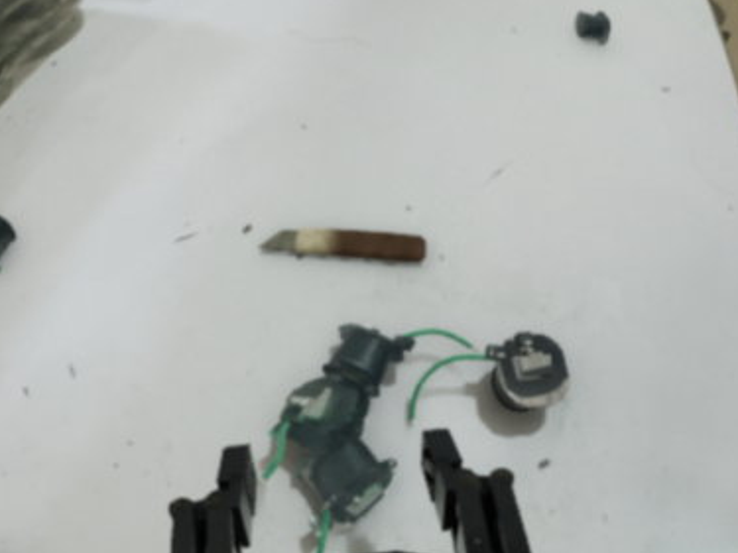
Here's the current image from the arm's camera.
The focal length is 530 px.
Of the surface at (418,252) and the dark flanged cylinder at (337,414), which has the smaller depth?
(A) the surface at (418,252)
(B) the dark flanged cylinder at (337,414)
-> B
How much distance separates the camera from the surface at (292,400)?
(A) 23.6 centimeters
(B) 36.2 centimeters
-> A
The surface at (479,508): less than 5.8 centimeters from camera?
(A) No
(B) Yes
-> A
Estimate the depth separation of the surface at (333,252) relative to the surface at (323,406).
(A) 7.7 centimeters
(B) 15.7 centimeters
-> A
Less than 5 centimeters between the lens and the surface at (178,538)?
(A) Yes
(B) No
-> B
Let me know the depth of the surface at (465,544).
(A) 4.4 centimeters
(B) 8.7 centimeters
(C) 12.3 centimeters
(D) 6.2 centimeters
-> C
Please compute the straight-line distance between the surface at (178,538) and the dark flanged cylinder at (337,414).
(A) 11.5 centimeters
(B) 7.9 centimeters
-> A
